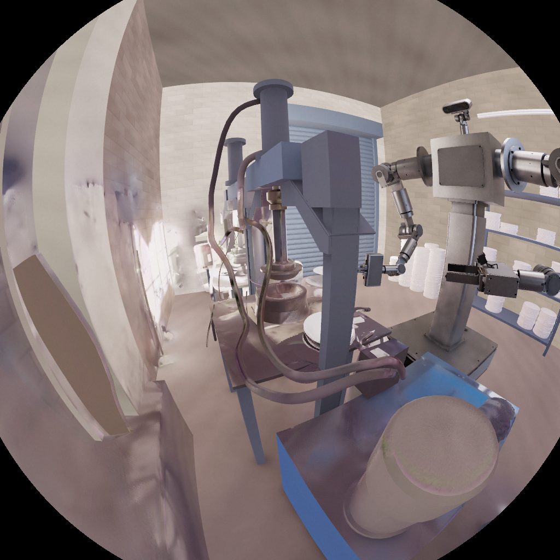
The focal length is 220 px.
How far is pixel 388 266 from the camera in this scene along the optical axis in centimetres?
104.1

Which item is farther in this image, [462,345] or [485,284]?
[462,345]

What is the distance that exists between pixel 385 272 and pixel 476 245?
487 mm

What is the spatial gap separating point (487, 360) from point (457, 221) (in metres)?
0.73

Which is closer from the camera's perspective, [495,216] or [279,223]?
[279,223]

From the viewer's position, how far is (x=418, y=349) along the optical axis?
0.88 meters

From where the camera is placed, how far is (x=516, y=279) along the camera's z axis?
262mm

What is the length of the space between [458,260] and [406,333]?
0.47 m

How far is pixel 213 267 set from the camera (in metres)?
1.25

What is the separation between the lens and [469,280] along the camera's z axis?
1.187 feet

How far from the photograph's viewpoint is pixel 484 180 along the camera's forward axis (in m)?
0.53

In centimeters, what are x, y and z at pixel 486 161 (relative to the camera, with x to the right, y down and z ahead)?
(79.4, -45.6, 49.0)

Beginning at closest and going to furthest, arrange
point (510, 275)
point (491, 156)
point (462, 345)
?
point (510, 275), point (491, 156), point (462, 345)

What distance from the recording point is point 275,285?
3.065 feet

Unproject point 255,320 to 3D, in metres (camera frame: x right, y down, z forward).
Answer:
(-0.092, 0.154, 0.821)

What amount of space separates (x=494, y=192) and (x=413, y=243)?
59.9cm

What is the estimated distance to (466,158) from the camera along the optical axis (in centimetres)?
57.5
